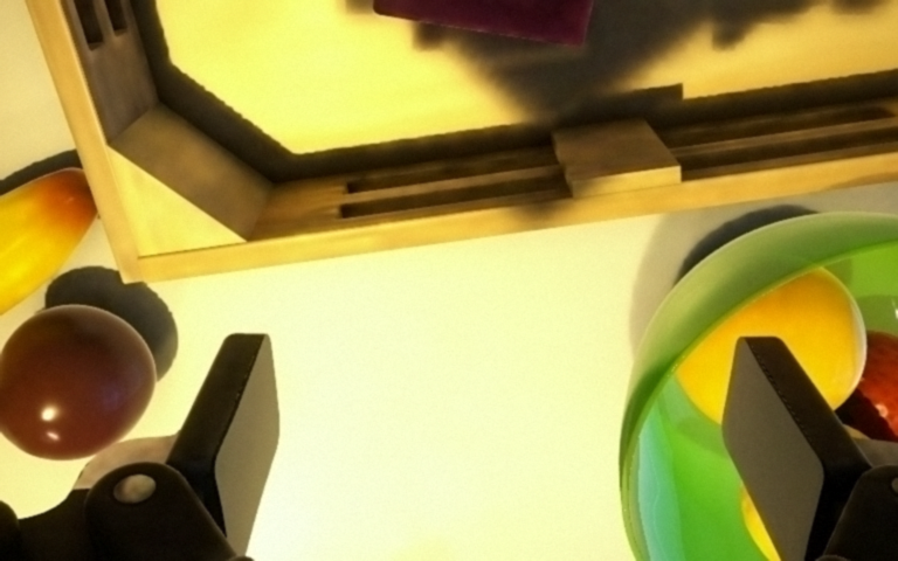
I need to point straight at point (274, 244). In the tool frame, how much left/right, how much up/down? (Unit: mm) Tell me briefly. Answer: It's 59 mm to the left and 17 mm down.
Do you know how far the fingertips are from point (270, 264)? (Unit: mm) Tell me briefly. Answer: Right now, point (270, 264) is 110 mm from the gripper tips.
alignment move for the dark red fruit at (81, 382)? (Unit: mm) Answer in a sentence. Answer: To point right at the dark red fruit at (81, 382), I need to shift 127 mm to the left and 68 mm down.
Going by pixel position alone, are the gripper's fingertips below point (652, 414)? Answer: No.
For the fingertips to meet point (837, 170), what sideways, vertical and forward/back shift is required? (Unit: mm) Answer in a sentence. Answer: For the tool tip to get to point (837, 170), move it 99 mm to the right, 5 mm up and 91 mm forward.
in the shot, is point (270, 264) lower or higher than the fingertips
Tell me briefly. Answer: Point (270, 264) is higher in the shot.
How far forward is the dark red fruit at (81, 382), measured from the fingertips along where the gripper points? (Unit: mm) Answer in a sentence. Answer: Looking down the gripper's axis, the fingertips are behind the dark red fruit at (81, 382) by 97 mm.
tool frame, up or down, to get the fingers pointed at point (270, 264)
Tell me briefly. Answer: Shift down.
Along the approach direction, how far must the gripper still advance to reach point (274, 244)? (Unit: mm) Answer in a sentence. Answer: Along the gripper's pointing direction, point (274, 244) lies ahead of the fingertips by 89 mm.
